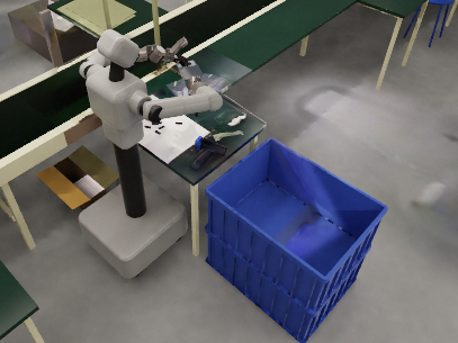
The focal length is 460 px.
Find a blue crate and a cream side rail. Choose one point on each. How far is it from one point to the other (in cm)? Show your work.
Blue crate: pixel (307, 232), depth ≈ 255.9 cm
Cream side rail: pixel (83, 119), depth ≈ 266.7 cm
Gap across the image ≈ 142.5 cm
Depth gap = 266.7 - 255.9 = 10.8 cm
Total distance = √(gap across the image² + depth gap²) = √(142.5² + 10.8²) = 142.9 cm
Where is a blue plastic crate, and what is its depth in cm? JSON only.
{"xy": [281, 315], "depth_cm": 247.6}
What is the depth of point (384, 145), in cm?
355.0
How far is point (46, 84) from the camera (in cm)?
292.5
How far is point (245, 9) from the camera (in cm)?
361.8
